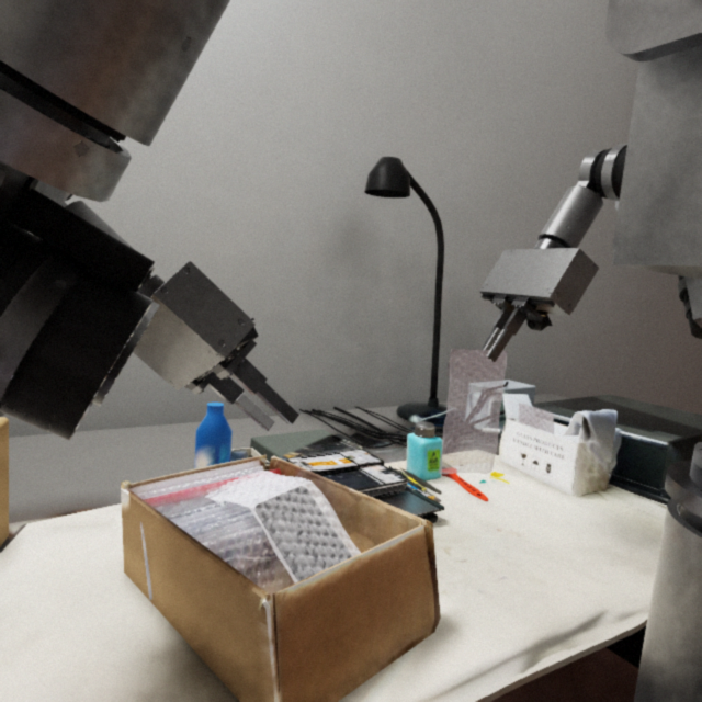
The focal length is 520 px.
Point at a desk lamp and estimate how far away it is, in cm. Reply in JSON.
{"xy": [392, 173], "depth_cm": 120.2}
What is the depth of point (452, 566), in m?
0.64
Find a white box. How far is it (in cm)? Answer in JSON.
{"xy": [566, 470], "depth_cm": 90.9}
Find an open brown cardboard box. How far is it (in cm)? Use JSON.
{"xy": [349, 606], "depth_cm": 43.9}
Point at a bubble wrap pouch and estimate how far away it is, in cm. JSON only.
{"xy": [473, 374], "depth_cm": 69.7}
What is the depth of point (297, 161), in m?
1.24
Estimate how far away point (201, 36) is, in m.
0.20
